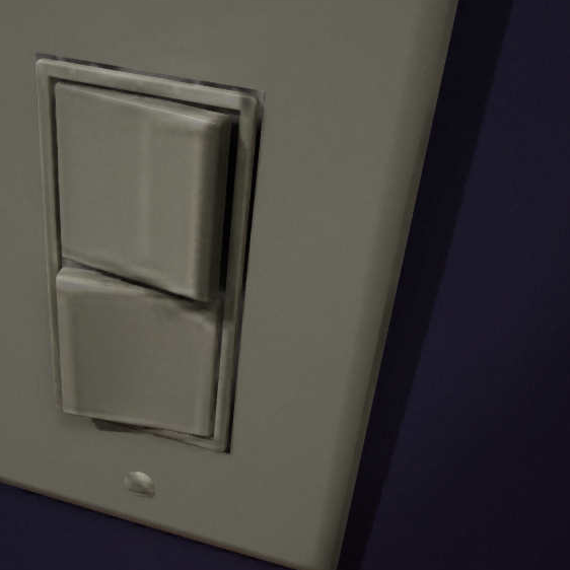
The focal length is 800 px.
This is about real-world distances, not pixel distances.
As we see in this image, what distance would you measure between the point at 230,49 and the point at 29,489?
0.106 metres

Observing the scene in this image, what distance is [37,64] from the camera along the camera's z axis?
0.371 ft

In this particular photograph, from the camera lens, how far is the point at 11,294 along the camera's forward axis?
138mm

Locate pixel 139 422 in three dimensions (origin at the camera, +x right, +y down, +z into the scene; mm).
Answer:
(-26, 25, 143)

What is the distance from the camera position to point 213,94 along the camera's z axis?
0.110 meters

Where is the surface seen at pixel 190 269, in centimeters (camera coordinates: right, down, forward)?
(-1.5, -0.2, 12.1)

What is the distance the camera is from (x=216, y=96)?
0.110 meters

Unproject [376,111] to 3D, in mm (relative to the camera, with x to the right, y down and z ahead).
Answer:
(12, -23, 108)

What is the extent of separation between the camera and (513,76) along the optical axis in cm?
11.1

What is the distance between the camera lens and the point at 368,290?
12.2 centimetres

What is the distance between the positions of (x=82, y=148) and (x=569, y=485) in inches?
3.90

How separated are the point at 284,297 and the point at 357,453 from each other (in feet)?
0.113

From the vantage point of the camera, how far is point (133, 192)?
118 mm

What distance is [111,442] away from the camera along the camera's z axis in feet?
0.499

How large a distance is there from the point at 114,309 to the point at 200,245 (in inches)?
0.85

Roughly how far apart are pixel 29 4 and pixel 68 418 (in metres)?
0.078

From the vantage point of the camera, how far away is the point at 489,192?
0.394 ft
